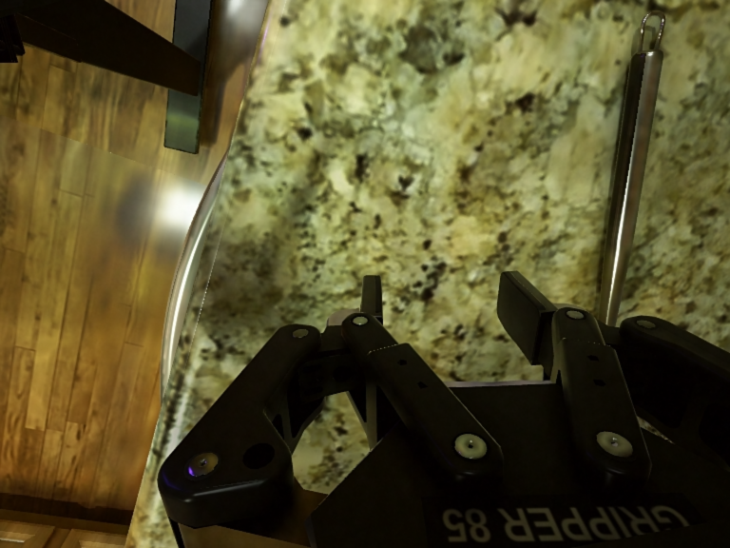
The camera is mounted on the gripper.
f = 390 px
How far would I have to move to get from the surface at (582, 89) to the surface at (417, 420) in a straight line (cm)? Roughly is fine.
24 centimetres

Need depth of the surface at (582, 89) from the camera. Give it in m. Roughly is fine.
0.23 metres

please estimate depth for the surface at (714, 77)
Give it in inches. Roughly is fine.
9 inches

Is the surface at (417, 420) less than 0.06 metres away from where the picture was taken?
no

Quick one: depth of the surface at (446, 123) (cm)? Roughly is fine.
23 centimetres

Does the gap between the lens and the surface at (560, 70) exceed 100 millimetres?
yes

